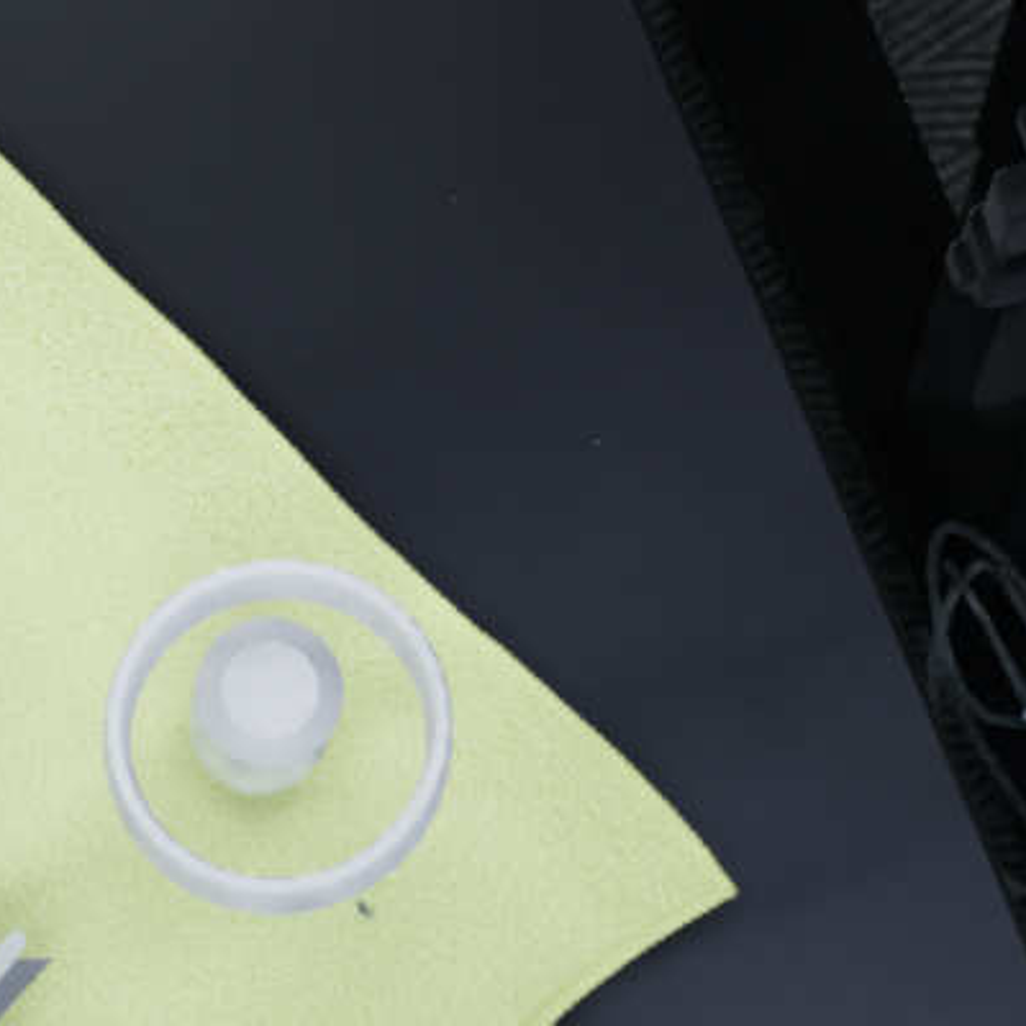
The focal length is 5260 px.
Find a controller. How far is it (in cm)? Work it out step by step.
Position in the image: (311, 888)
Opposite edges: (278, 559), (278, 915)
Size in pixels = 915 - 559 = 356 px
True size ~ 8.6 cm
Depth = focal length * true size / size in pixels = 5260 * 8.6 / 356 = 127.1 cm
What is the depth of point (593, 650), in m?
1.38
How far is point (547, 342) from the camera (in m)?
1.41
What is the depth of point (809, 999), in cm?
135.2
